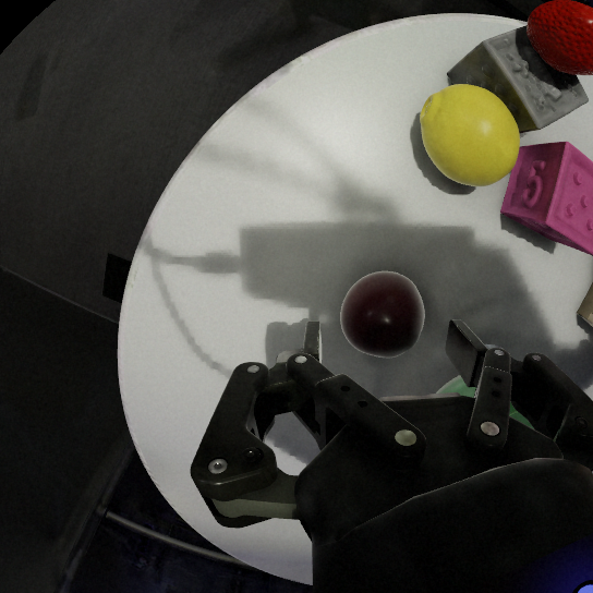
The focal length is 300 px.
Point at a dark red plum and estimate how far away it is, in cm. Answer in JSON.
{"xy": [388, 312], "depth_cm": 15.5}
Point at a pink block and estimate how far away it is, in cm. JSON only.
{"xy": [556, 194], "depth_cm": 12.0}
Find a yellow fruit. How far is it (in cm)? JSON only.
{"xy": [485, 134], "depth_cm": 10.6}
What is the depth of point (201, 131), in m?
0.95
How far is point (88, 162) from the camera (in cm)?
93.4
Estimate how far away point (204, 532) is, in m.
0.35
